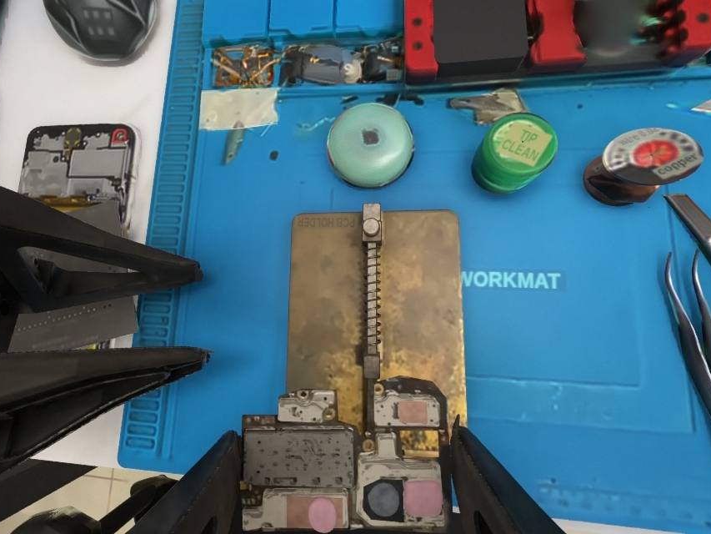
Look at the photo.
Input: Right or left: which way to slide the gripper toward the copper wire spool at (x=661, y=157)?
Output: right
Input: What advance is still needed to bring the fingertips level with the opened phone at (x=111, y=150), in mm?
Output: approx. 125 mm
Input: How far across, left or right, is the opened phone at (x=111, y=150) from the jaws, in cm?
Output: left: 14.2 cm
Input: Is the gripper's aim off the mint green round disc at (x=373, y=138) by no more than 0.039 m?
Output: no
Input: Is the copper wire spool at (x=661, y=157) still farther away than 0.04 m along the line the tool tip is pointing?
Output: yes
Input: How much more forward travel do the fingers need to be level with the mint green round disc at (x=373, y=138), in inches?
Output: approx. 3.9 in
